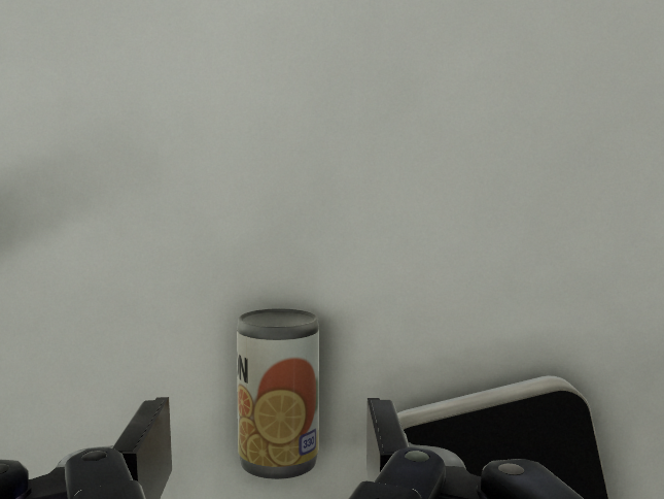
Query: What's the camera's distance to the small toy can located at [282, 396]?
Result: Approx. 8.9 inches.
Query: What's the depth to the spot at [622, 340]?
Result: Approx. 10.1 inches.
Query: Is the spot at [283, 437] less than 6.1 inches from the camera? (Y/N)
Result: N.
Query: camera to the spot at [363, 269] distance pls
Result: Approx. 9.8 inches.
